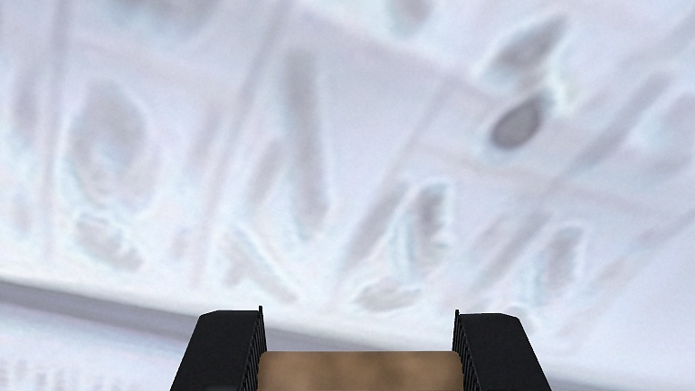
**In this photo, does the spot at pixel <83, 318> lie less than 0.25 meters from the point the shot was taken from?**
yep

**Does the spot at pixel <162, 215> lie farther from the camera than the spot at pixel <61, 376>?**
nope

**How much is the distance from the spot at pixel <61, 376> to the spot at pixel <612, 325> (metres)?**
0.154 meters

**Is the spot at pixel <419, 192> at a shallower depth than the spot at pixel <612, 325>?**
yep

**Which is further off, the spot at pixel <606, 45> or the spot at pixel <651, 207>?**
the spot at pixel <651, 207>

